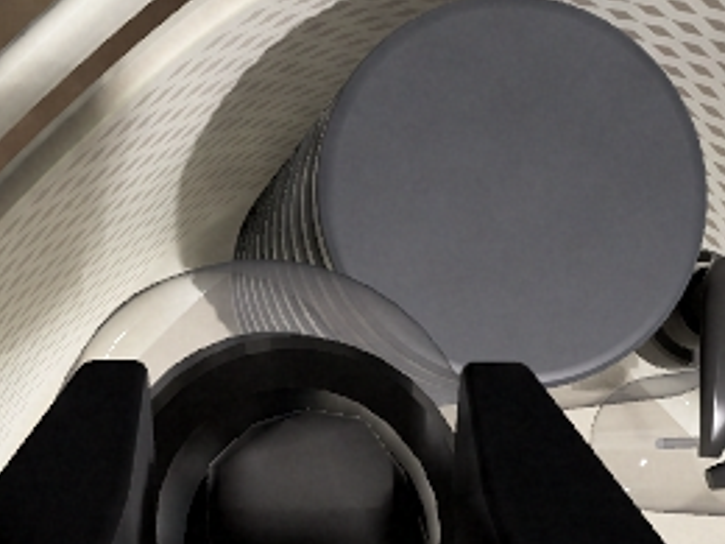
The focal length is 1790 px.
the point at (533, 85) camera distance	35 cm
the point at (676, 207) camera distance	35 cm
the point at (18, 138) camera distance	51 cm
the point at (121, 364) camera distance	11 cm
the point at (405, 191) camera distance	34 cm
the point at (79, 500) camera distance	10 cm
